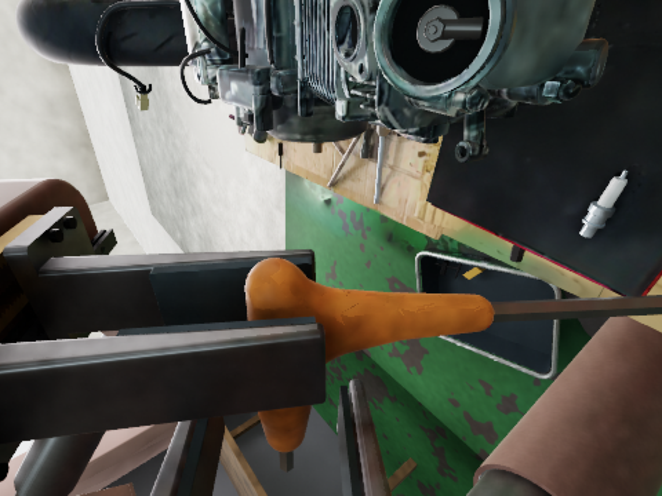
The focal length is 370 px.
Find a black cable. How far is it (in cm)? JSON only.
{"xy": [142, 99], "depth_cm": 49.6}
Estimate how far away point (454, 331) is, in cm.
9.1
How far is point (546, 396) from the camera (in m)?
0.63
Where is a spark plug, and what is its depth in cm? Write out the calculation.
Pixel: (615, 188)
Edge pixels: (582, 235), (624, 179)
Size in pixels = sqrt((624 - 582)^2 + (235 - 179)^2) = 70 px
Physical size: about 5.5 cm
Distance from the camera = focal length * physical size / size in pixels = 370 * 5.5 / 70 = 29.1 cm
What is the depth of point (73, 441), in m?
0.39
